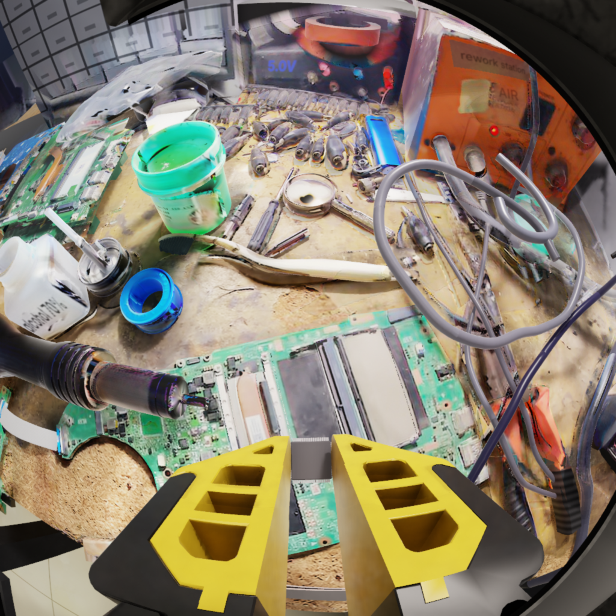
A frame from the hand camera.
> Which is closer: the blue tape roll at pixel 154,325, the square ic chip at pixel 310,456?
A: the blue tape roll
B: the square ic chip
B: the square ic chip
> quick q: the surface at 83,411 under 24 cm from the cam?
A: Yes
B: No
A: Yes
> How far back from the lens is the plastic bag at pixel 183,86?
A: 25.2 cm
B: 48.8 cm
A: 25.2 cm
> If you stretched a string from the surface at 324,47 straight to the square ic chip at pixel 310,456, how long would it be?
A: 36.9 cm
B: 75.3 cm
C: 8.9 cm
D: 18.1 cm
A: 36.9 cm
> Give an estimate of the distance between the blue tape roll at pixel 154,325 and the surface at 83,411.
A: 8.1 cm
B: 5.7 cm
A: 8.1 cm
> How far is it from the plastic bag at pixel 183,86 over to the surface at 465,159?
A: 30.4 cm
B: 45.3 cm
A: 30.4 cm
